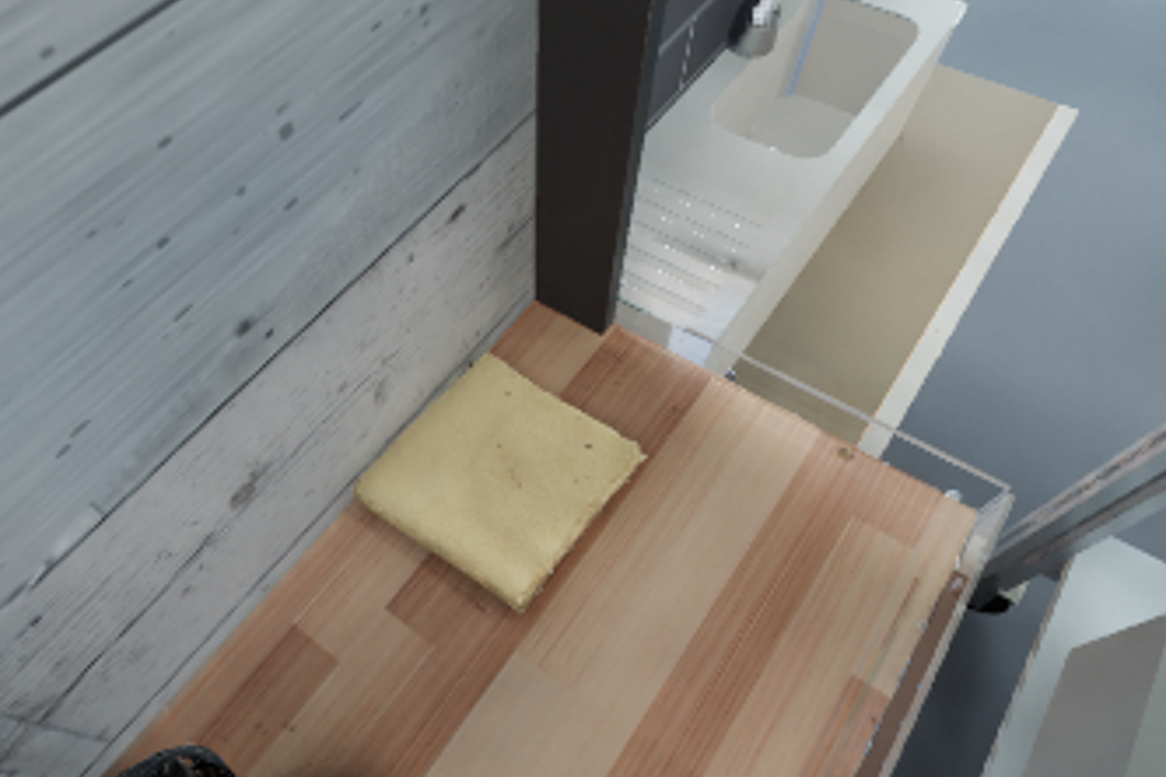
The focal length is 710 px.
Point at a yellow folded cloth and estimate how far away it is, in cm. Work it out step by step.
Pixel: (498, 463)
Edges: (424, 413), (577, 535)
Size in pixels = √((577 - 424)² + (535 - 413)²) = 196 px
Physical size ≈ 10.0 cm
Distance from the camera = focal length × physical size / size in pixels = 710 × 10.0 / 196 = 36.2 cm
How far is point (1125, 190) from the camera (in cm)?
112.1
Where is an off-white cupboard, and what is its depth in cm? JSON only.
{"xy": [894, 414], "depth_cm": 45.1}
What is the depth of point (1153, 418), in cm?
93.3
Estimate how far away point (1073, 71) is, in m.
1.259
